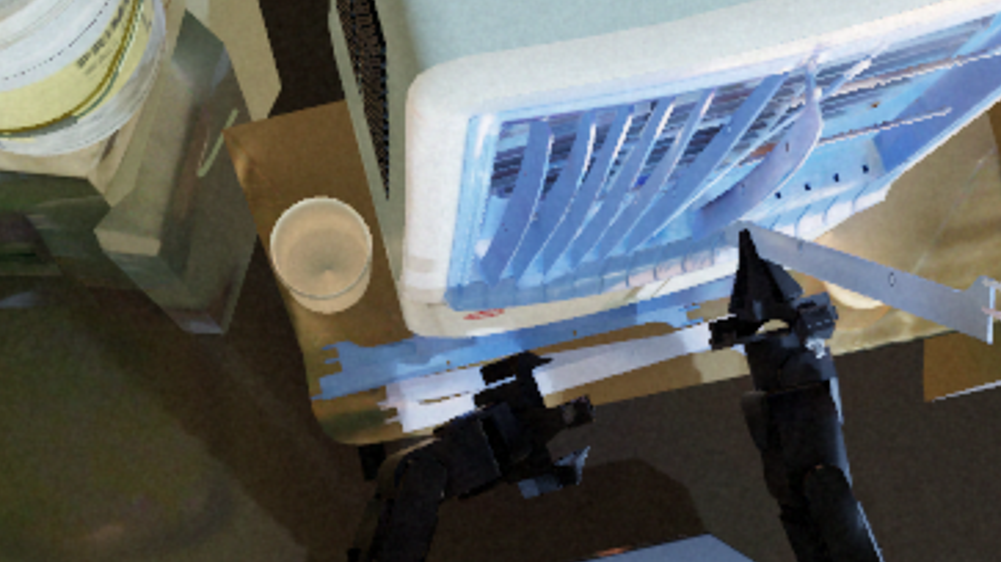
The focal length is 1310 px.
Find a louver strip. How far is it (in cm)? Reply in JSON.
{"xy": [974, 304], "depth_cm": 81.9}
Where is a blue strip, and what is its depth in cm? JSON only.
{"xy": [362, 378], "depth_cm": 162.5}
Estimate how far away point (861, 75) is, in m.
1.068
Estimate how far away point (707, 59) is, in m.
0.768
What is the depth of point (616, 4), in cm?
76.1
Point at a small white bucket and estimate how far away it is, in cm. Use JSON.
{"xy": [337, 241], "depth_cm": 164.3}
